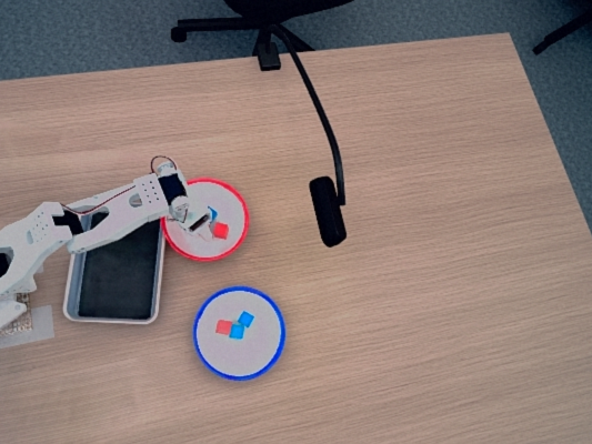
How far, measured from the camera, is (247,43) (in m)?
1.845

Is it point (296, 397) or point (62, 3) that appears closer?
point (296, 397)

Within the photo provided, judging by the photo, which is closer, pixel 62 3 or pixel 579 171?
pixel 62 3

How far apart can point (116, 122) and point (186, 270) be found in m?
0.292

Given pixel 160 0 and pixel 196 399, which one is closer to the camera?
pixel 196 399

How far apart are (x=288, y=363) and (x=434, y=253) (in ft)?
1.070

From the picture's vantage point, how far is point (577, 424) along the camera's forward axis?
855 millimetres

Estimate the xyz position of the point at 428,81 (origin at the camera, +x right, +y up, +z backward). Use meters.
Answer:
(0.263, 0.281, -1.018)

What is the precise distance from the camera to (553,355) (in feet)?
2.905

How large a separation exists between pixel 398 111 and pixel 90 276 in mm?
635

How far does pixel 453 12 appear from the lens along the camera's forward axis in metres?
2.078

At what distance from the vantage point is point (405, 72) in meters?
1.014

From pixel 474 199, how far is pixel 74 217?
0.698 m

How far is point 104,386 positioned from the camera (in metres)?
0.732

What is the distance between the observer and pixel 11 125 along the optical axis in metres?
0.826

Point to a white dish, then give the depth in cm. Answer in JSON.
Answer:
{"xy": [228, 364], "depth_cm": 76.3}

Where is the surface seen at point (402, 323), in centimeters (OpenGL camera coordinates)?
(17.8, -17.0, -85.1)

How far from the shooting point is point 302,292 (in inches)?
32.86
